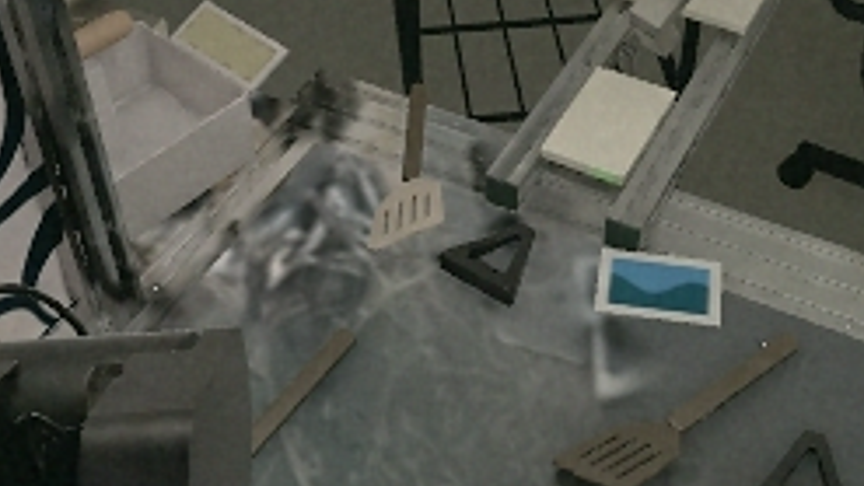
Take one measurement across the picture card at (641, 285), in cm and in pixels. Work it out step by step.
Actual size: about 9.4 cm
Opposite edges: (598, 280), (719, 294)
Apparent size = sqrt((719 - 598)^2 + (294 - 280)^2) = 122 px
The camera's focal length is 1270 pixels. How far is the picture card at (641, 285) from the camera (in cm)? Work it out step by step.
Distance from the camera = focal length * actual size / apparent size = 1270 * 9.4 / 122 = 97.9 cm
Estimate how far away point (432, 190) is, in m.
1.032
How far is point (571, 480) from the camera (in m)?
0.867
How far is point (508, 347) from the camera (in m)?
0.949
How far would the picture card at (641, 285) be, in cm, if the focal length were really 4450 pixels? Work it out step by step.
Distance from the camera = focal length * actual size / apparent size = 4450 * 9.4 / 122 = 342.9 cm
